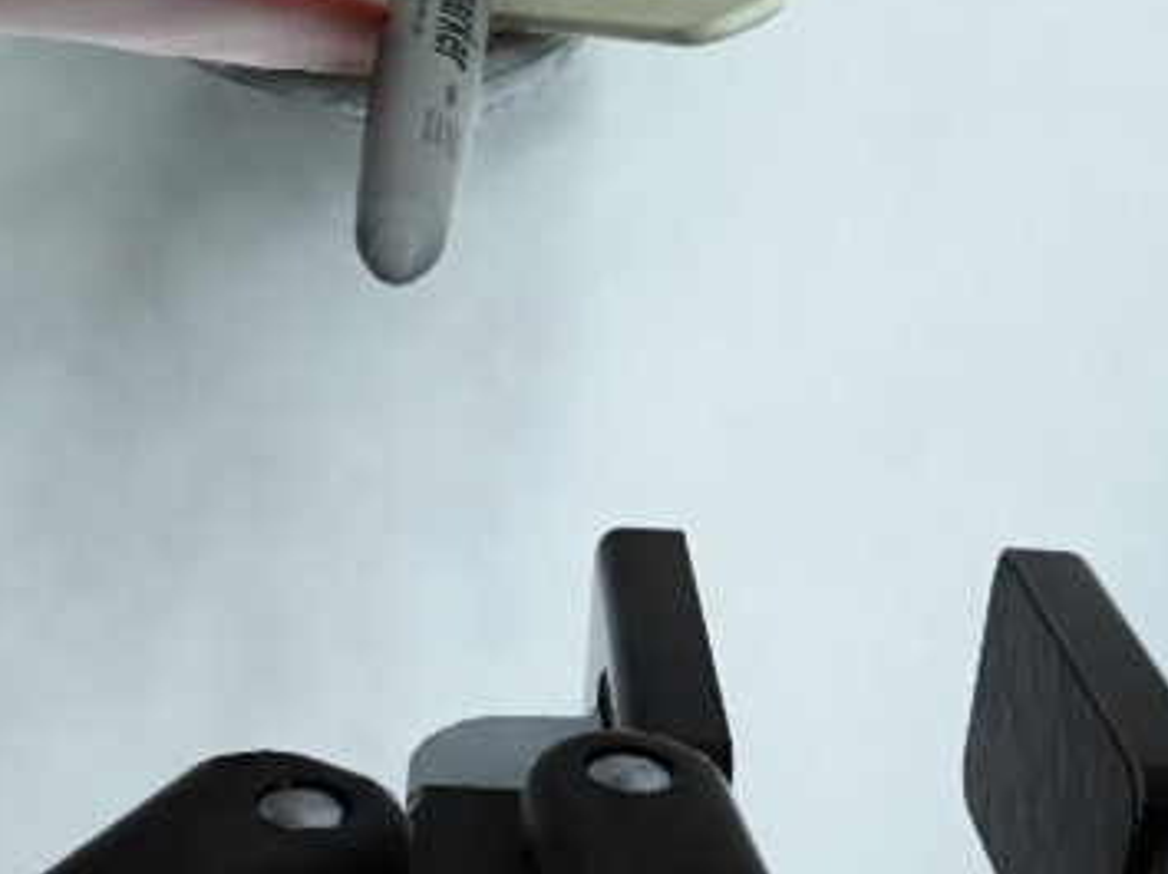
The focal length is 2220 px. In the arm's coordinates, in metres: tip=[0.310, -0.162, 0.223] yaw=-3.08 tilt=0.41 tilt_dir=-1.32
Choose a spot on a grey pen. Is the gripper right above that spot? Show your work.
Grey pen: at (433, 130)
Where the gripper would land: (688, 590)
Offset right in the picture ≈ -0.034 m
Offset up in the picture ≈ 0.046 m
Picture right, in the arm's axes = (cos(yaw), sin(yaw)) = (cos(-3.08), sin(-3.08)) = (-0.998, -0.062)
Picture up, in the arm's axes = (-sin(yaw), cos(yaw)) = (0.062, -0.998)
Move = offset right · picture right + offset up · picture up = -0.034 · (-0.998, -0.062) + 0.046 · (0.062, -0.998) = (0.037, -0.044) m
Target = tip + move = (0.310, -0.162) + (0.037, -0.044) = (0.347, -0.206) m
Distance to move = √(0.037² + (-0.044)²) = 0.057 m
Lined up (within 0.02 m)? 0.057 ≥ 0.02, so no
